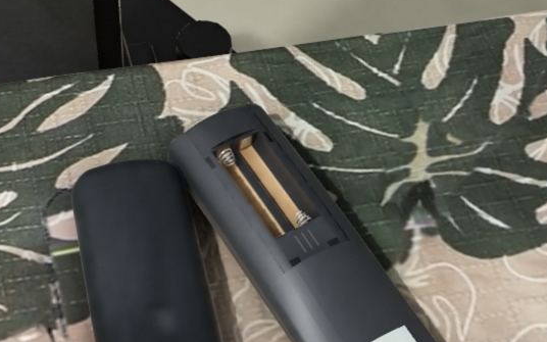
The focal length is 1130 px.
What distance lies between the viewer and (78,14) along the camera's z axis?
82.6 centimetres

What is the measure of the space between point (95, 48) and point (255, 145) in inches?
16.35

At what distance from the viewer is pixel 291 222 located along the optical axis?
17.95 inches

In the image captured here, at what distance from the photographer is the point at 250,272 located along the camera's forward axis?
441mm

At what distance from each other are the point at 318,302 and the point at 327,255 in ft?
0.063

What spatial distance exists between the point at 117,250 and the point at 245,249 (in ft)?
0.163

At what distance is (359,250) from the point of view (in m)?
0.444

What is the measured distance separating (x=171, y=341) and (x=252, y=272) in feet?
0.154

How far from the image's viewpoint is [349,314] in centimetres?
42.6

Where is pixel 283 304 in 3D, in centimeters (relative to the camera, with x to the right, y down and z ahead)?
(0.4, 5.1, 43.1)

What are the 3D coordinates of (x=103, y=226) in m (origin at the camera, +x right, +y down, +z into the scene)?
(-0.066, 0.021, 0.439)

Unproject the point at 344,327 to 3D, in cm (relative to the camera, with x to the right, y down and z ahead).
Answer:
(2.7, 5.9, 42.4)

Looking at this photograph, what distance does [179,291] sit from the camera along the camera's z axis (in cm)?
42.4

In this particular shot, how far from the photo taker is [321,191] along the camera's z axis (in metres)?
0.459

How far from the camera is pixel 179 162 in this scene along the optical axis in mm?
466

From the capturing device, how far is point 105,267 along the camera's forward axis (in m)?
0.429
